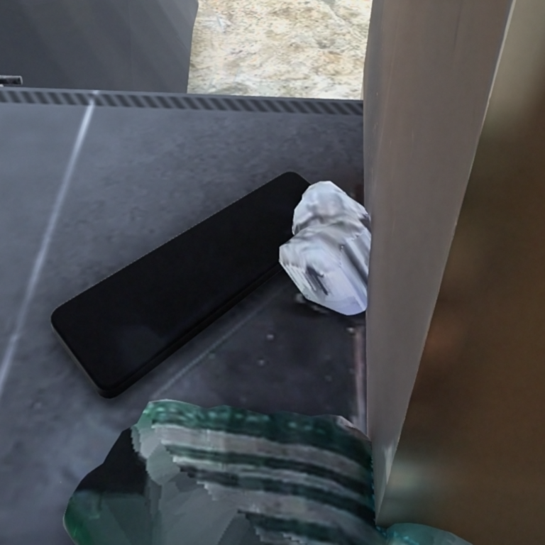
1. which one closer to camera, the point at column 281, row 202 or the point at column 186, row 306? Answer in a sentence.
I'd say the point at column 186, row 306.
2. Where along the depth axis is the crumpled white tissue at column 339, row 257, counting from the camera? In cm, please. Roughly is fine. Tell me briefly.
31cm.
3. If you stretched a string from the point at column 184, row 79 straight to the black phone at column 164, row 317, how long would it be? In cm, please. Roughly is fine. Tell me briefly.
Approximately 43cm.
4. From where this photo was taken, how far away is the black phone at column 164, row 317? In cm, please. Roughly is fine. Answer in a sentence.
It's roughly 30cm from the lens.
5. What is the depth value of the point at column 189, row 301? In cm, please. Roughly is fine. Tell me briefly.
Estimated at 31cm.
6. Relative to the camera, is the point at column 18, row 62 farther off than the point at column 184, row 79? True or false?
false
